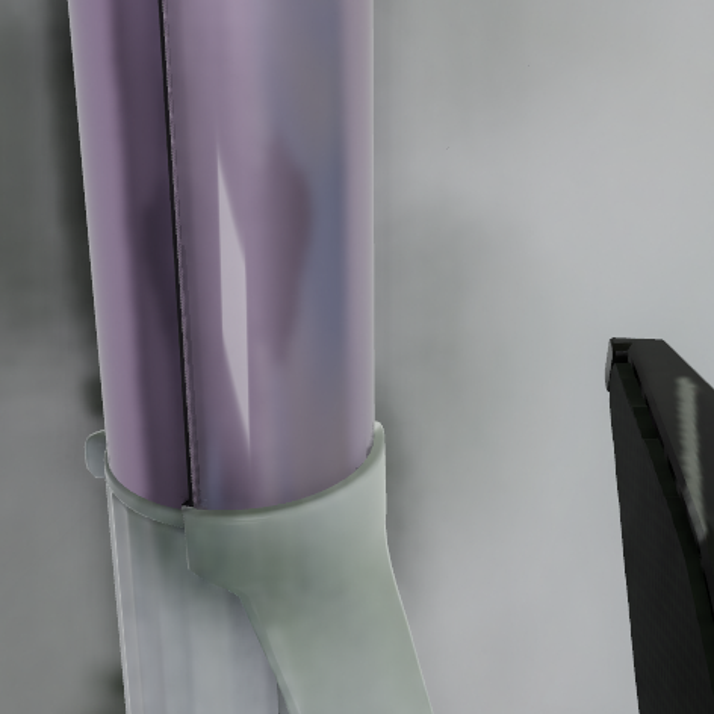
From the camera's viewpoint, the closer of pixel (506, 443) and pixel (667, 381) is pixel (667, 381).
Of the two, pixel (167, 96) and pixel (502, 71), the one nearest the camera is pixel (167, 96).
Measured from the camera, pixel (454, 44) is 16 cm away.
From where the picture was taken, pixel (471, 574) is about 19 cm away.
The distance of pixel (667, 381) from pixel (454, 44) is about 6 cm.
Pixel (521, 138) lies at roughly 16 cm from the camera.
